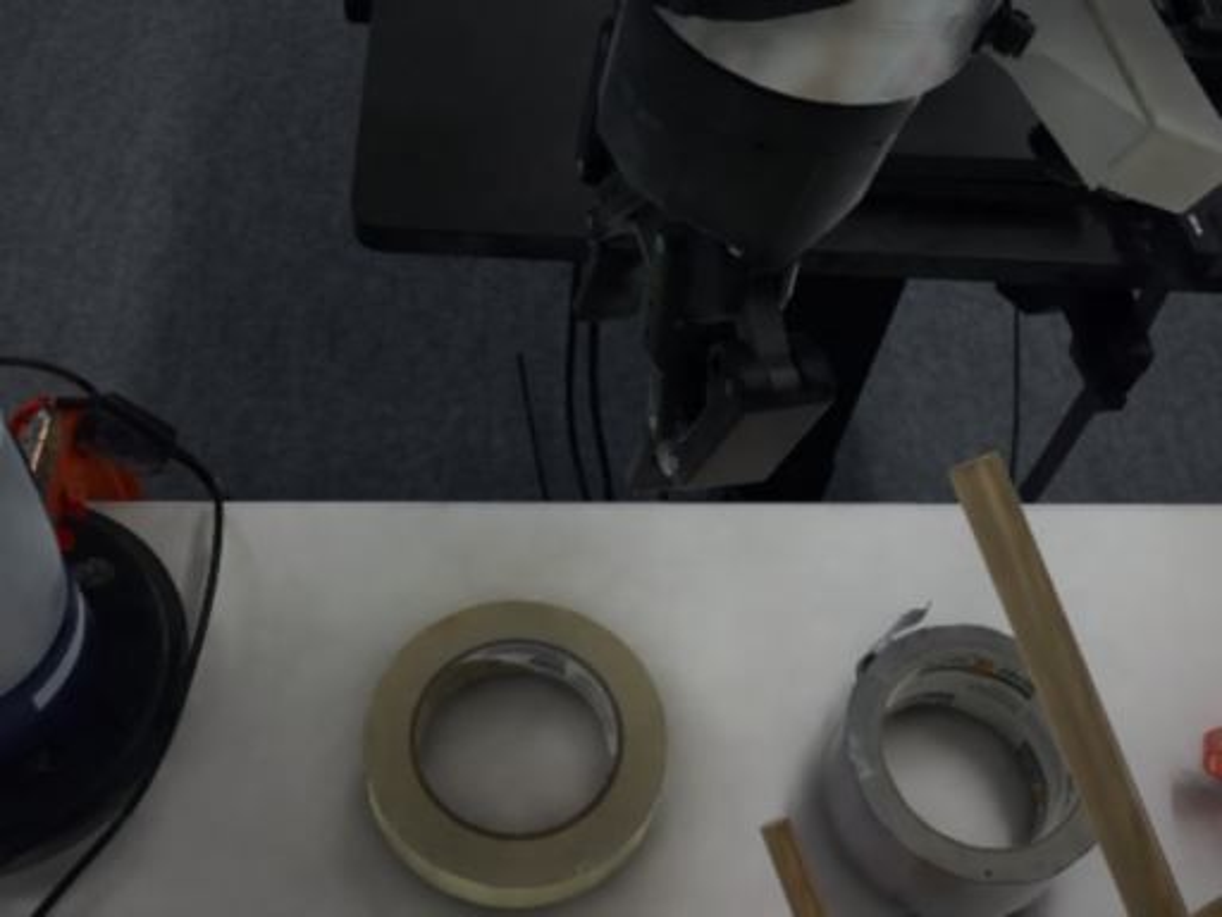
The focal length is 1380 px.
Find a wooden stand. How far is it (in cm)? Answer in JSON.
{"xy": [1032, 626], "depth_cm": 22.1}
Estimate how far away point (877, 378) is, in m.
1.607
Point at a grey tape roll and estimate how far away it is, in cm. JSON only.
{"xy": [972, 877], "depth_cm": 48.5}
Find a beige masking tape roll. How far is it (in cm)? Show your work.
Location: (392, 791)
Opposite edges: (515, 599), (515, 906)
Apparent span = 906 - 599 = 307 px
Actual span ~ 11.9 cm
Depth = focal length * actual span / apparent span = 1380 * 11.9 / 307 = 53.5 cm
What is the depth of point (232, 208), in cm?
166.6
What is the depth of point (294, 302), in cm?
159.6
